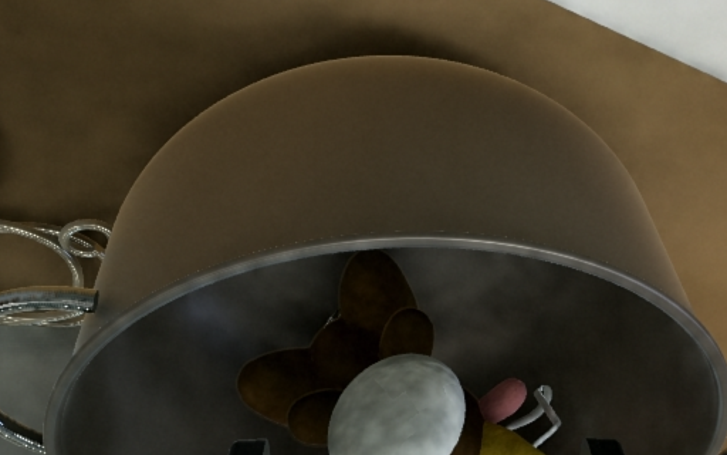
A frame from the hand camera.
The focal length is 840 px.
how much farther the point at column 676, row 253 is than the point at column 161, row 125 = 32 millimeters
range to the point at column 128, row 90 = 165 millimeters
3D dist the brown white toy at column 398, row 387 to the point at column 128, row 90 = 78 millimeters
the point at column 80, row 213 camera distance = 189 millimeters
the point at column 726, row 181 or the point at column 142, row 192 nearer camera = the point at column 142, row 192
distance from camera to the brown white toy at column 398, row 387 = 164 millimeters
the point at column 112, row 134 distance to camera = 173 millimeters
